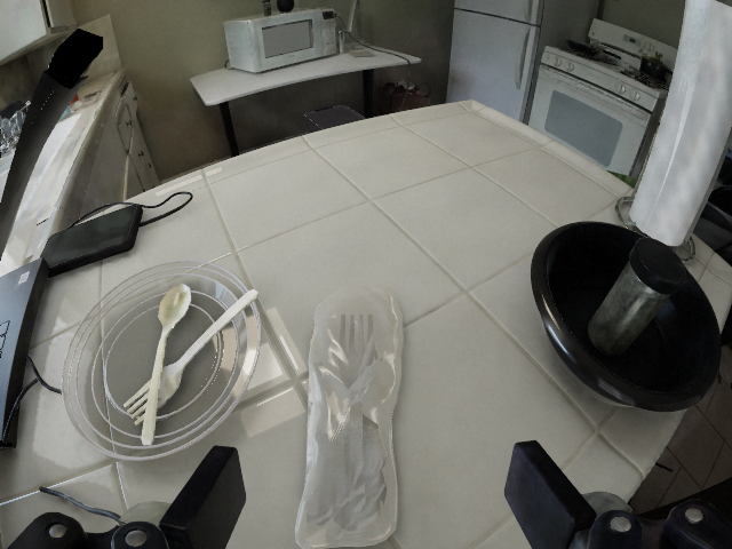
Q: Check whether the distance from the camera to the surface at (500,154) is below 30 centimetres.
A: No
Q: Find the depth of the plastic packet at (349,499). I need it in cm. Leave out the unit.
A: 16.8
Q: How far is the white microwave at (269,49) from where the picture was taken, in cm? Leave out the unit.
A: 153.2
Q: how about the plastic spoon at (168,304), is it farther than 50 centimetres from the camera
A: No
Q: Compute the depth of the surface at (659,368) in camera coordinates. I need it in cm. Leave out the unit.
A: 21.8
Q: How far are the surface at (33,136) and the white microwave at (269,49) from each other, in cm? Leave out the unit.
A: 196.6
Q: Tell me the distance between the camera and the surface at (275,519). I need it in cm. Leave out the unit.
A: 16.9
Q: closer one? the surface at (653,483) / the surface at (33,136)
A: surface at (33,136)
